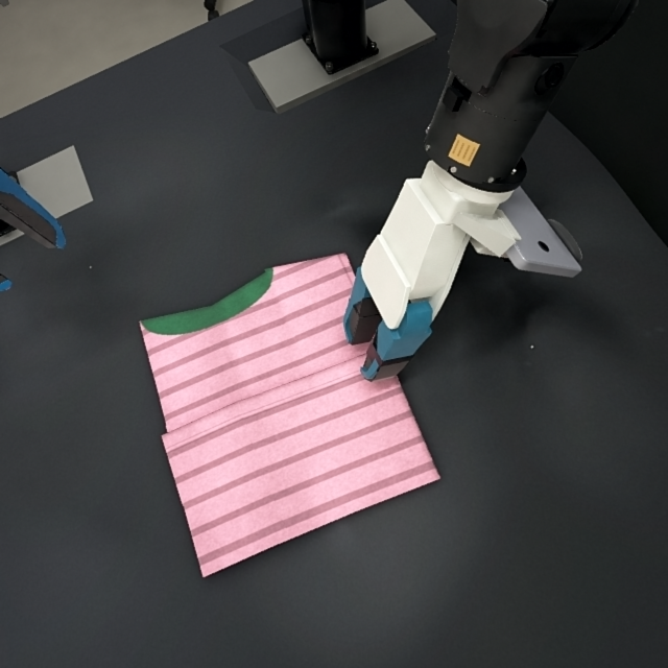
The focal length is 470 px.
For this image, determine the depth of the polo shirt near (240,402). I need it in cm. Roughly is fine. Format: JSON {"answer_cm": 47}
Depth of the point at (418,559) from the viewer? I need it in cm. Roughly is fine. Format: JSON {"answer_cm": 42}
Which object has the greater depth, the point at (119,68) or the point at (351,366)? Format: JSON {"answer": "point at (119,68)"}
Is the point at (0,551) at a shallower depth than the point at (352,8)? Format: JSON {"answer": true}
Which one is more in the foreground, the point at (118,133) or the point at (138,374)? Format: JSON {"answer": "point at (138,374)"}
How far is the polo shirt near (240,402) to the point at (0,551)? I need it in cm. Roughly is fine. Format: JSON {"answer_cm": 29}
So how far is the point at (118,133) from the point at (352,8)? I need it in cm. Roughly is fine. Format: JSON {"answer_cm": 35}
